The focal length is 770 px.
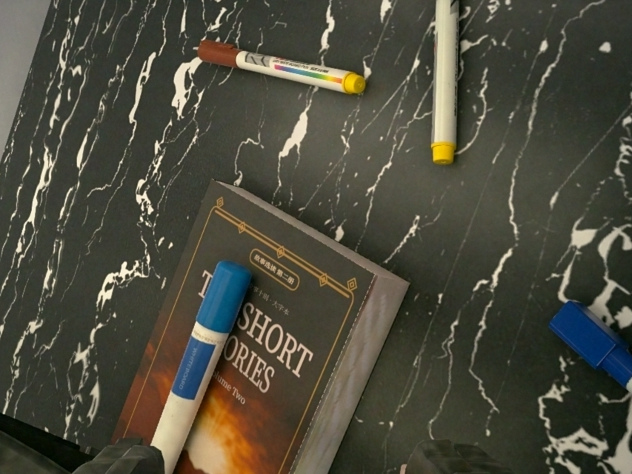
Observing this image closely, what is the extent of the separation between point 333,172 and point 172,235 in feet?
0.450

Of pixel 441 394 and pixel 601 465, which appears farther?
pixel 441 394

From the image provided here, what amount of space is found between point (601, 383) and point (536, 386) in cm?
2.5

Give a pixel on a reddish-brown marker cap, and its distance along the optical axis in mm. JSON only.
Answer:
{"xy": [225, 52], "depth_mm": 455}

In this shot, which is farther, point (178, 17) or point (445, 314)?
point (178, 17)

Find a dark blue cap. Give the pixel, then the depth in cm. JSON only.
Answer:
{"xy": [576, 332], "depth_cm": 27.3}

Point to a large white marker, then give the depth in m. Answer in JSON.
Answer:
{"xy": [197, 377], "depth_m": 0.376}

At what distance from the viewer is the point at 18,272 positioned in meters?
0.624

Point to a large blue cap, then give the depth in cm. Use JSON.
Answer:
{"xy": [216, 311], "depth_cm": 37.0}

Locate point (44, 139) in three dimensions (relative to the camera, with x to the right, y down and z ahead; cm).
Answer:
(-22.7, -8.1, 63.5)

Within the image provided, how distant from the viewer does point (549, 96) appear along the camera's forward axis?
31.2 centimetres

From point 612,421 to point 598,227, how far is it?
0.070m

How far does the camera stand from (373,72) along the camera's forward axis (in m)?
0.383

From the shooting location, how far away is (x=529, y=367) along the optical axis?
0.297m

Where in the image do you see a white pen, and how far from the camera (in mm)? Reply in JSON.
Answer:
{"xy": [445, 131], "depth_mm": 334}

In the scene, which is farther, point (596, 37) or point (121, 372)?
point (121, 372)

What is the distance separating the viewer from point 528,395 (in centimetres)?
29.5

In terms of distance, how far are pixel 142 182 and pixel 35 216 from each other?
0.509 feet

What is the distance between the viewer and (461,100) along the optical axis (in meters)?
0.342

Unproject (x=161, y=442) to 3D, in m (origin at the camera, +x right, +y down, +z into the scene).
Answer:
(-0.077, 0.103, 0.383)

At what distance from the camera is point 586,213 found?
0.958ft

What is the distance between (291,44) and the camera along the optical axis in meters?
0.432
